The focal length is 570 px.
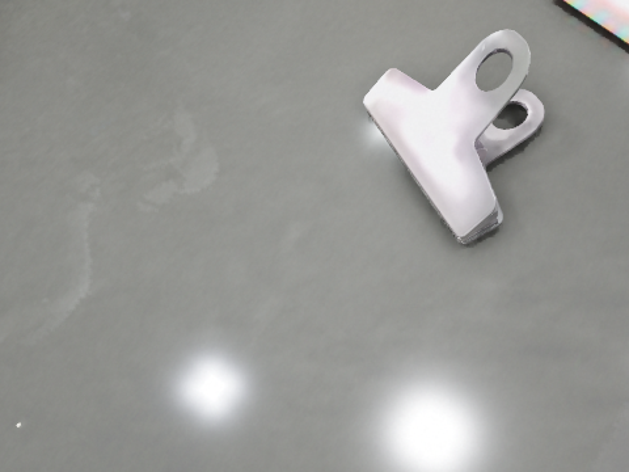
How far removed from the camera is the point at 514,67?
21.8 cm

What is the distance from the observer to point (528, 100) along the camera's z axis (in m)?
0.256

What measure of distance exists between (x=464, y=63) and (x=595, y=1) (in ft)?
0.293

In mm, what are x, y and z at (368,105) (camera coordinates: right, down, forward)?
(26, -62, 270)

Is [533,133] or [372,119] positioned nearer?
[533,133]

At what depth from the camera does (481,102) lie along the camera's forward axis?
22.8cm

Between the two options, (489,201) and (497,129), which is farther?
(497,129)

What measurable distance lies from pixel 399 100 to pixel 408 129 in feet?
0.050

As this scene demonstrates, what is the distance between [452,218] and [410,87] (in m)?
0.063

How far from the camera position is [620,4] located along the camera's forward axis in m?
0.266

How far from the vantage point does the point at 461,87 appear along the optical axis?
0.235m

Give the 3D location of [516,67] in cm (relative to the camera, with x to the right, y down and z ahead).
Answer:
(7.8, -6.4, 21.7)

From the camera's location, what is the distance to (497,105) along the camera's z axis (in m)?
0.223

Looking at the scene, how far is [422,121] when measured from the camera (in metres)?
0.248

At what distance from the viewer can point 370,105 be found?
0.270 meters

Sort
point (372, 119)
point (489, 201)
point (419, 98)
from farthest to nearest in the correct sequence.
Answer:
point (372, 119) → point (419, 98) → point (489, 201)

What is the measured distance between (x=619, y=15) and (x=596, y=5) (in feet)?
0.037
